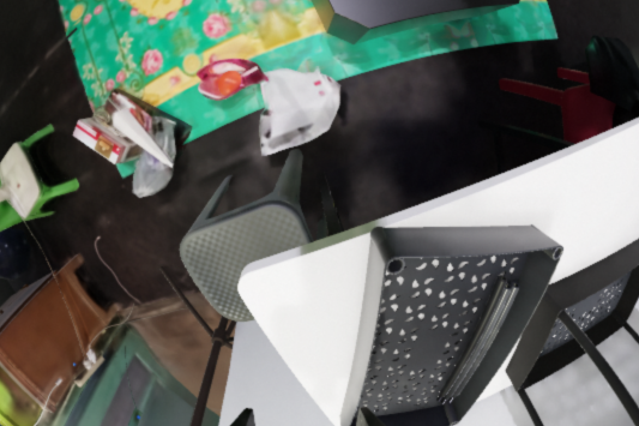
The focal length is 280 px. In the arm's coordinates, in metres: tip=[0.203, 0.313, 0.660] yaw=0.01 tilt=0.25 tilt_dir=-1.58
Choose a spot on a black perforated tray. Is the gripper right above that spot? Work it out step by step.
Black perforated tray: pixel (395, 253)
Where the gripper would land: (302, 142)
Gap right in the image ≈ 0.062 m
Gap up in the image ≈ 0.014 m, ignoring height (the point only appears below the landing spot because of the viewpoint)
Image right, in the arm's axes = (cos(yaw), sin(yaw)) = (cos(0.01), sin(0.01)) = (1.000, 0.010)
Image up, in the arm's axes = (-sin(yaw), cos(yaw)) = (-0.010, 1.000)
Move = gap right × image right + gap up × image up = 0.062 × (1.000, 0.010) + 0.014 × (-0.010, 1.000) = (0.062, 0.015) m
New position = tip + move = (0.203, 0.313) + (0.062, 0.015) = (0.265, 0.328) m
Length of the move = √(0.062² + 0.015²) = 0.064 m
Lined up (within 0.02 m)? 0.064 ≥ 0.02, so no
